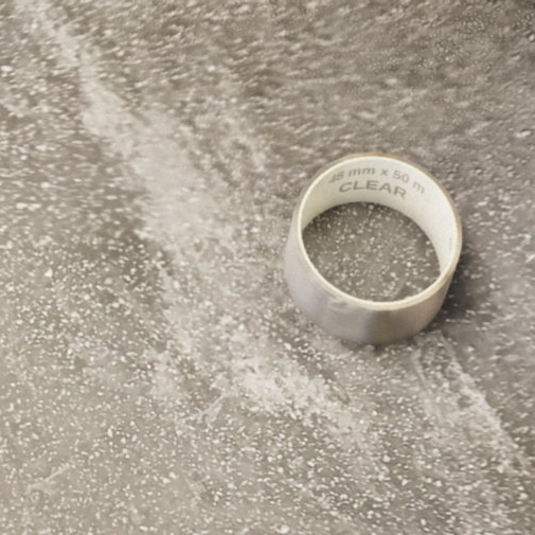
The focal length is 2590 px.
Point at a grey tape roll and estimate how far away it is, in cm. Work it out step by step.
Position in the image: (346, 319)
Edges: (349, 342), (396, 155)
Size in the image = √((396 − 349)² + (342 − 155)²) = 193 px
True size ≈ 9.6 cm
Distance = focal length × true size ÷ size in the image = 2590 × 9.6 ÷ 193 = 128.8 cm
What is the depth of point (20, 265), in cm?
132.1
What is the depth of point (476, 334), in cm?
131.4
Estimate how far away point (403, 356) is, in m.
1.309
